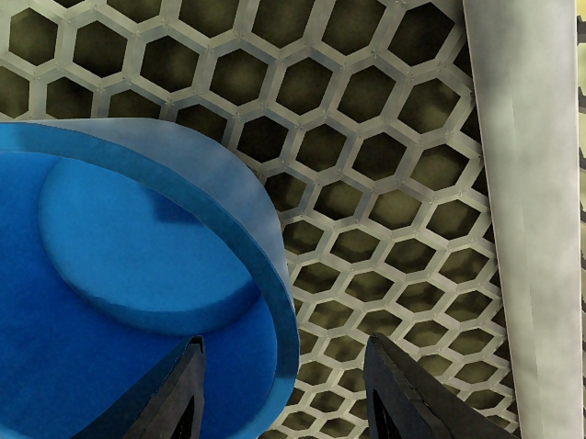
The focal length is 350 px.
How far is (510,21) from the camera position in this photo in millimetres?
87

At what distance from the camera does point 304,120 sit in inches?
4.68

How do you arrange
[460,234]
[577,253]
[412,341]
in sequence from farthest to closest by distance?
[412,341], [460,234], [577,253]

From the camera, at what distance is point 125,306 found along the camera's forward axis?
152 millimetres

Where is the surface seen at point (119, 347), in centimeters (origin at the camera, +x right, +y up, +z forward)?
(-7.3, -5.4, 14.7)

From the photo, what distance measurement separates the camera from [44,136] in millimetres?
67

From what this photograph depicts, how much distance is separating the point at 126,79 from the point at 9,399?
11.2cm

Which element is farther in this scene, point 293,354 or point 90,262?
point 90,262

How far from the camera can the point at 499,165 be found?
0.108 m

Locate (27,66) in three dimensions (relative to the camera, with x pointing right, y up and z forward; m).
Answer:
(-0.088, 0.051, 0.116)

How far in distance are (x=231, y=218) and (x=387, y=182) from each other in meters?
0.073

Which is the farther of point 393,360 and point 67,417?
point 67,417

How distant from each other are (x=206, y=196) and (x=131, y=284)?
0.096 meters

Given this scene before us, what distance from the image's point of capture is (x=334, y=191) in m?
0.158

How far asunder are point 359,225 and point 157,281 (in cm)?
8.6

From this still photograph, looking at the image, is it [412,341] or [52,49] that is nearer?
[52,49]

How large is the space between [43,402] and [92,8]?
0.430ft

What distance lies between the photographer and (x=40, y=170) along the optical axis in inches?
4.65

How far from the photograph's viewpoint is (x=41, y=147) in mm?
68

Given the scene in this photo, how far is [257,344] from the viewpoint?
124mm

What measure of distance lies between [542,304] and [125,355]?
16.1 centimetres

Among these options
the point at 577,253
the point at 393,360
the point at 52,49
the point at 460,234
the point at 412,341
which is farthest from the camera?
the point at 412,341

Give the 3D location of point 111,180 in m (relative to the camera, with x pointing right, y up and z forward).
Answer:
(-0.065, 0.014, 0.126)
